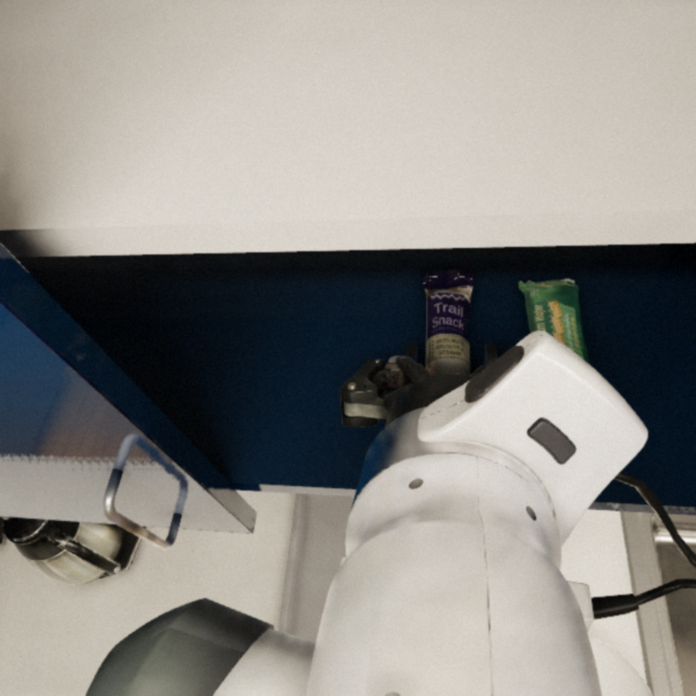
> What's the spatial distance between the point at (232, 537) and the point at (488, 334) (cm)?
78.0 cm.
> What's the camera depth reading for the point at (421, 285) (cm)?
52.0 cm.
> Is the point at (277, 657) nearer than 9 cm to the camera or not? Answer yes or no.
No.
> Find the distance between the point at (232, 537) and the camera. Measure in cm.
107.2 cm.
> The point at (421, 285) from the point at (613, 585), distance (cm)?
72.6 cm.
